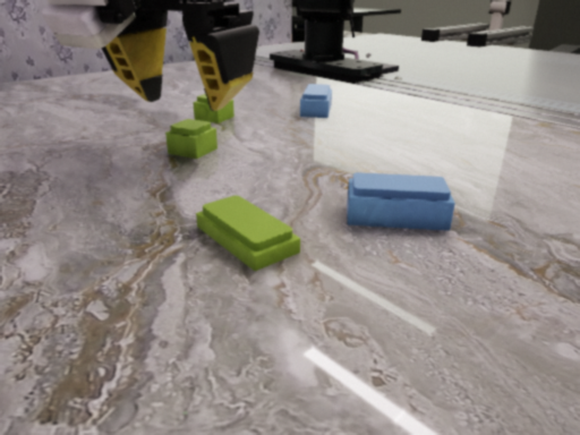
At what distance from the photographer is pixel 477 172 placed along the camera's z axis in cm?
37.9

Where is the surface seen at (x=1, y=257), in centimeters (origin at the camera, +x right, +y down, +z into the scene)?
(-15.9, 2.2, 25.8)

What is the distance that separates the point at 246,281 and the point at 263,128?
0.272m

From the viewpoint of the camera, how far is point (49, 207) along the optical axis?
314mm

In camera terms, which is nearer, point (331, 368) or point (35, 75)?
point (331, 368)

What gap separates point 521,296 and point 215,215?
16.8 cm

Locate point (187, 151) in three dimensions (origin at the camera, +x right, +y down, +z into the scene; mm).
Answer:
(-88, -57, 400)

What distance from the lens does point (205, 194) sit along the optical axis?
33.6 cm

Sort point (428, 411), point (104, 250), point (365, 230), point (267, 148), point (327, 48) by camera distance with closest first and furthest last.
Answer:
point (428, 411)
point (104, 250)
point (365, 230)
point (267, 148)
point (327, 48)

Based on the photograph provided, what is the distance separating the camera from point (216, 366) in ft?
0.616

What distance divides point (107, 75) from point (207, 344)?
0.648 meters

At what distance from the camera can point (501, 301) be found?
22.7 centimetres

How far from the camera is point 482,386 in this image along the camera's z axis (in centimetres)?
18.0

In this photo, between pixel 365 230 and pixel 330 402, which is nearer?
pixel 330 402

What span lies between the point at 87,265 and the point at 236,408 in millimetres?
129

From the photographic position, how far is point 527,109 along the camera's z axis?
1.890 feet

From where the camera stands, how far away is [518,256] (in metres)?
0.265
